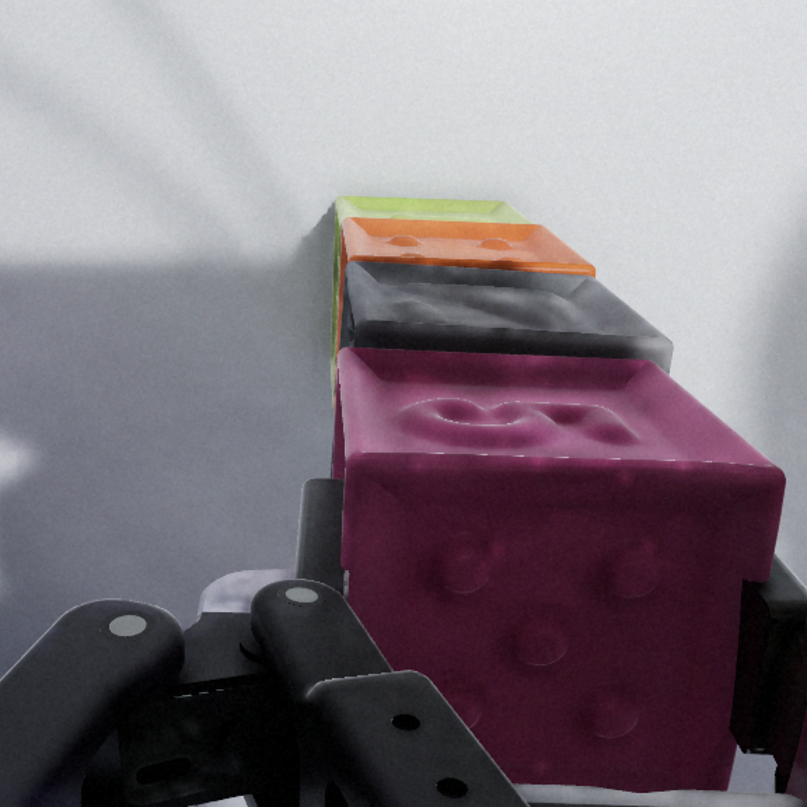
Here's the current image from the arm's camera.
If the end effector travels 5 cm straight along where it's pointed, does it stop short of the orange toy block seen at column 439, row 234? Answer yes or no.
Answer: Yes
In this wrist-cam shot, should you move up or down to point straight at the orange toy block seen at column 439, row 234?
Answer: Up
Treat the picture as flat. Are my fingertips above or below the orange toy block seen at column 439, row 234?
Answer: Below
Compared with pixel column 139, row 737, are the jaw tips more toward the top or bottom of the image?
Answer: Top
